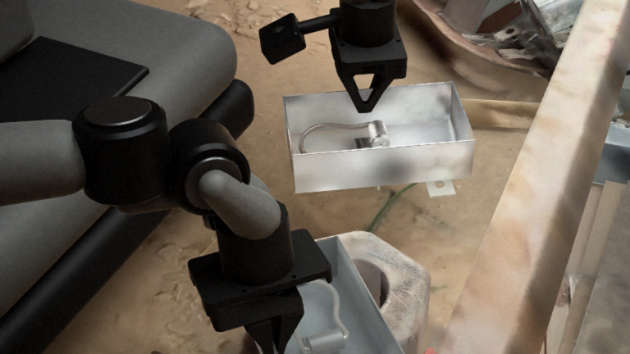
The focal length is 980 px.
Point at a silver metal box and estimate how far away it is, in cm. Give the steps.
Pixel: (362, 152)
Opposite edges: (287, 152), (474, 136)
Apparent size = √((474 - 287)² + (152 - 136)²) = 188 px
Physical size ≈ 19.9 cm
Distance = focal length × physical size / apparent size = 980 × 19.9 / 188 = 103.7 cm
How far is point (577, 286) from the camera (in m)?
0.999
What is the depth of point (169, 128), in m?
1.042
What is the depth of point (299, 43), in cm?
97.4
